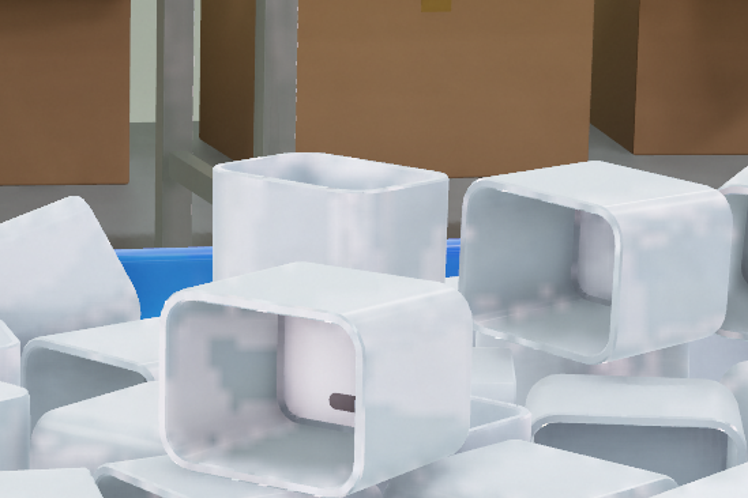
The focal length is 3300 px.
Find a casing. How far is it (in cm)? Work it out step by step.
Location: (319, 415)
Edges: (159, 375), (471, 384)
Size in the image = √((471 - 159)² + (384 - 375)²) = 312 px
Actual size ≈ 4.9 cm
Depth = focal length · actual size / size in the image = 3300 · 4.9 / 312 = 51.8 cm
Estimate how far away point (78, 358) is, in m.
0.622
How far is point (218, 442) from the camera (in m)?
0.525
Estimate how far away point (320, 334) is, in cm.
53.5
